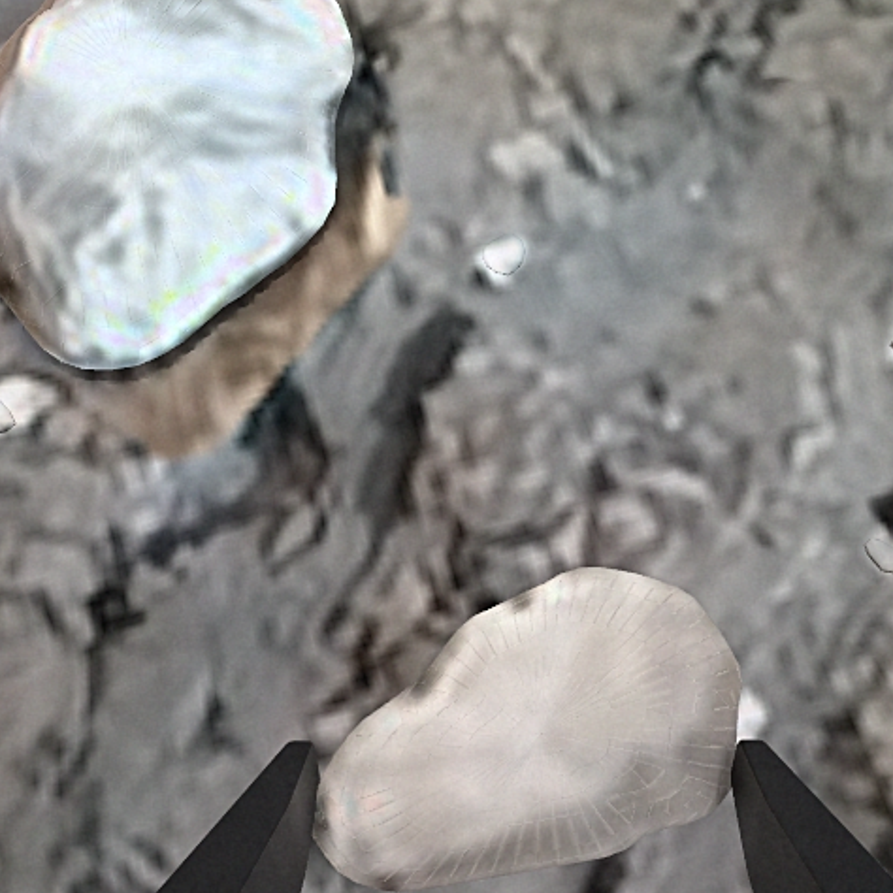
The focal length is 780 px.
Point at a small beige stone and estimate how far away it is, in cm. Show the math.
Pixel: (470, 794)
Opposite edges: (312, 828), (733, 653)
Span in pixels = sqrt((733 - 312)**2 + (828 - 653)**2) = 456 px
Physical span ~ 7.8 cm
Distance from the camera = focal length * physical span / span in pixels = 780 * 7.8 / 456 = 13.3 cm
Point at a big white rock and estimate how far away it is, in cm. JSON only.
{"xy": [202, 134], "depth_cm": 20.8}
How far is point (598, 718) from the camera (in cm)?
13.5
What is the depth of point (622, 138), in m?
0.238
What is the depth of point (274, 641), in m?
0.205
